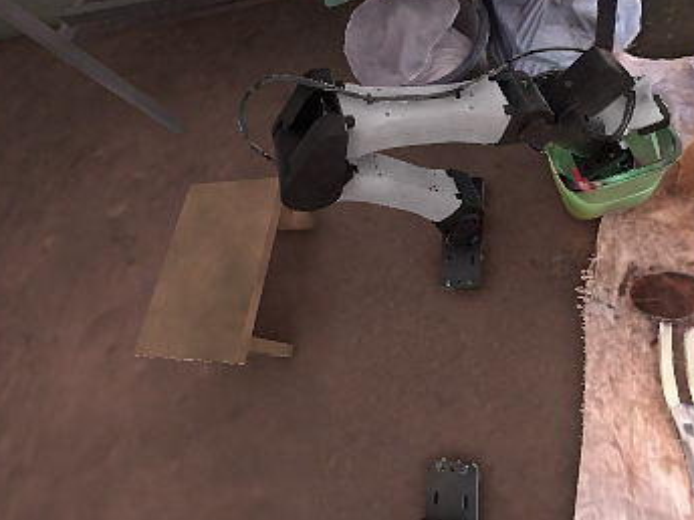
[INFO] the low stool at (192, 305) depth estimate: 30.7 inches
[INFO] the surface at (91, 33) camera distance: 35.9 inches
[INFO] depth of the surface at (396, 132): 16.5 inches
[INFO] depth of the surface at (339, 154): 16.0 inches
